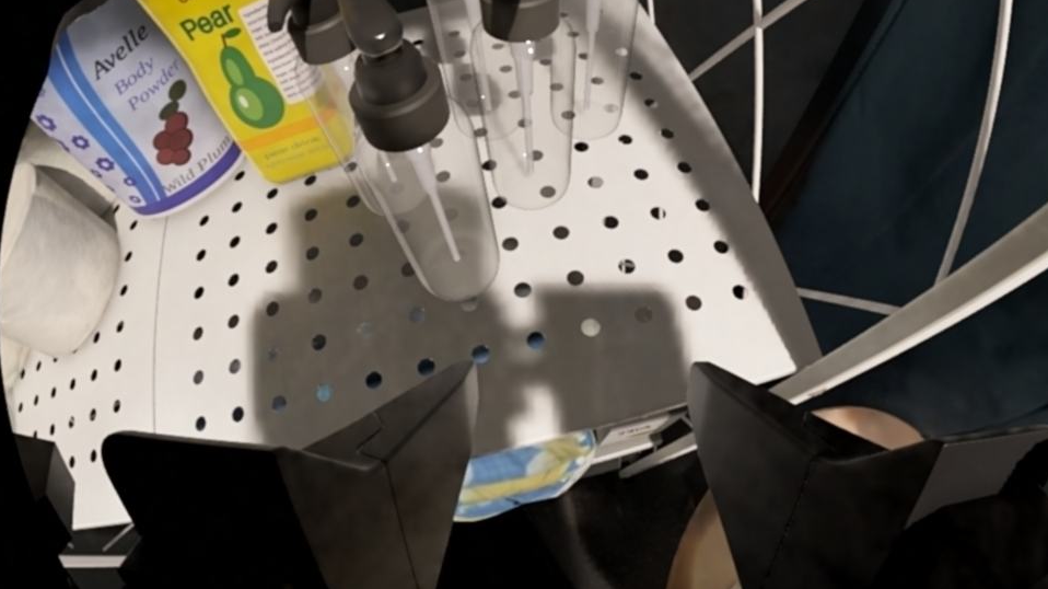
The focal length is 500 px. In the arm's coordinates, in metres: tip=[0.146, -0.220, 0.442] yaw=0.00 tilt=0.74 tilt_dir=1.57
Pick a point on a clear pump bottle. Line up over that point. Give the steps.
Clear pump bottle: pixel (507, 38)
Where the gripper would land: (559, 473)
Gap right in the image: about -0.021 m
Gap up in the image: about 0.116 m
Image right, in the arm's axes = (cos(yaw), sin(yaw)) = (cos(0.00), sin(0.00)) = (1.000, 0.000)
Image up, in the arm's axes = (-sin(yaw), cos(yaw)) = (0.000, 1.000)
Move = gap right * image right + gap up * image up = -0.021 * (1.000, 0.000) + 0.116 * (0.000, 1.000) = (-0.021, 0.116) m
New position = tip + move = (0.146, -0.220) + (-0.021, 0.116) = (0.125, -0.104) m
Length of the move = sqrt((-0.021)^2 + 0.116^2) = 0.118 m
Lined up before the move (within 0.02 m)? 0.118 >= 0.02, so no
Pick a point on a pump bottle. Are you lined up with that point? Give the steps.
Pump bottle: pixel (443, 233)
Where the gripper would land: (559, 473)
Gap right in the image: about -0.045 m
Gap up in the image: about 0.062 m
Image right, in the arm's axes = (cos(yaw), sin(yaw)) = (cos(0.00), sin(0.00)) = (1.000, 0.000)
Image up, in the arm's axes = (-sin(yaw), cos(yaw)) = (0.000, 1.000)
Move = gap right * image right + gap up * image up = -0.045 * (1.000, 0.000) + 0.062 * (0.000, 1.000) = (-0.045, 0.062) m
New position = tip + move = (0.146, -0.220) + (-0.045, 0.062) = (0.101, -0.158) m
Length of the move = sqrt((-0.045)^2 + 0.062^2) = 0.077 m
Lined up (within 0.02 m)? 0.077 >= 0.02, so no
